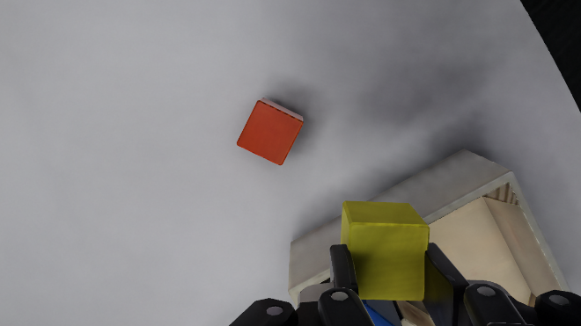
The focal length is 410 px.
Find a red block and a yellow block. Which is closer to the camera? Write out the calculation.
Red block: at (265, 140), depth ≈ 23.4 cm
Yellow block: at (378, 256), depth ≈ 15.2 cm
Comparison: 15.2 < 23.4
Closer: yellow block
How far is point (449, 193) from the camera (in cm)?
22.0
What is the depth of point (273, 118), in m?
0.233
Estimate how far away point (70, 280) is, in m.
0.267
